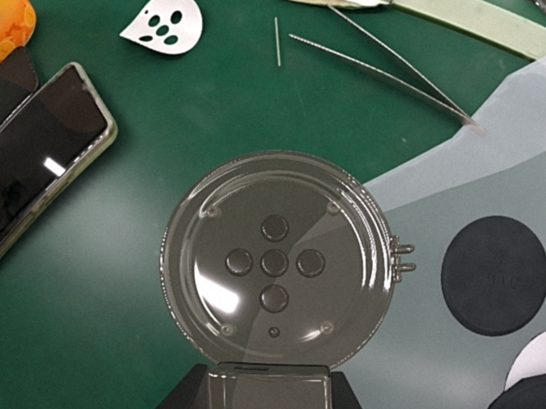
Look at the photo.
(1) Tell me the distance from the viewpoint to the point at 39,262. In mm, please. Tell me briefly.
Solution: Close to 196mm.
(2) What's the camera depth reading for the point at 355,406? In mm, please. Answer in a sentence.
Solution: The depth is 95mm.
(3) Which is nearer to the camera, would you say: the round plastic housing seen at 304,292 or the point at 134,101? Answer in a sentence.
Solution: It's the round plastic housing seen at 304,292.
